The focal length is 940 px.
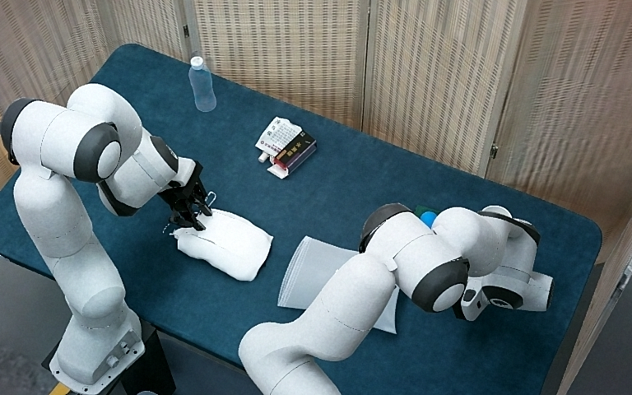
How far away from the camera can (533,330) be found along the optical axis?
7.084 ft

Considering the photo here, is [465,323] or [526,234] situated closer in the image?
[526,234]

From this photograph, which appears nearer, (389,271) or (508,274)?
(389,271)

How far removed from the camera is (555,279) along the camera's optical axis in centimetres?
223.1

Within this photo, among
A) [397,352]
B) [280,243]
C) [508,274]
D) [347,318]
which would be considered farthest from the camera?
[280,243]

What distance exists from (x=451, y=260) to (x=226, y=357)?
72.5 centimetres

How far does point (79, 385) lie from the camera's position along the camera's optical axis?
2079 mm

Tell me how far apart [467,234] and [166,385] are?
3.585 ft

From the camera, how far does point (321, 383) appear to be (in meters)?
1.683

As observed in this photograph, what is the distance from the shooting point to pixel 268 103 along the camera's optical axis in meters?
2.528

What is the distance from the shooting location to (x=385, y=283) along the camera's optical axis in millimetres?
1588

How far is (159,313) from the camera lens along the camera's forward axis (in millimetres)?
2191

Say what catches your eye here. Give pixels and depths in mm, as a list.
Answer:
- clear bottle (199,87): 2423 mm

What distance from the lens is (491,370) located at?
2.107 metres

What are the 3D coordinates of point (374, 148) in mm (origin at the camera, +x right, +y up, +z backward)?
(152, 127, -2444)

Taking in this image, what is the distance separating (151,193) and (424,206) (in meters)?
0.688

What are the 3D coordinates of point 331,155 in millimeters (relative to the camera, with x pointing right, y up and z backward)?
(39, 107, -2432)

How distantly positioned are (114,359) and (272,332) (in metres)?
0.507
